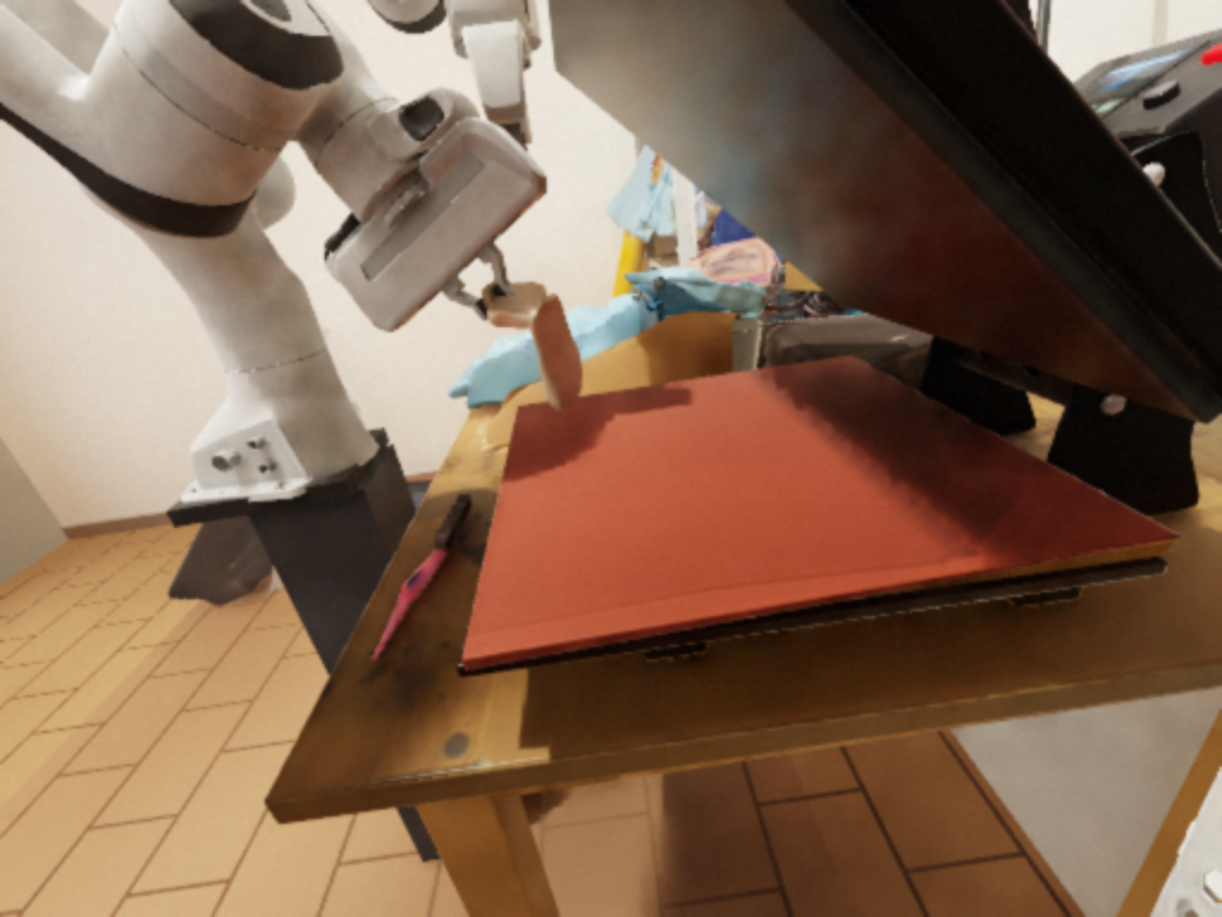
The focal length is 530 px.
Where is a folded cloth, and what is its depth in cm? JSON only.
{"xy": [566, 378], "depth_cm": 50.1}
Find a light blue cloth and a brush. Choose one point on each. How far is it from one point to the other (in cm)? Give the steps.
Light blue cloth: at (702, 292), depth ~ 78.9 cm
Brush: at (454, 524), depth ~ 48.9 cm
Gap in the image plane ~ 41.7 cm
Depth gap = 78.9 - 48.9 = 30.0 cm
Total distance = sqrt(gap in the image plane**2 + depth gap**2) = sqrt(41.7**2 + 30.0**2) = 51.4 cm
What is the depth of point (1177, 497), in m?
0.383
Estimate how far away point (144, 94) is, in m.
0.309
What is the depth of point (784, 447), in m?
0.407
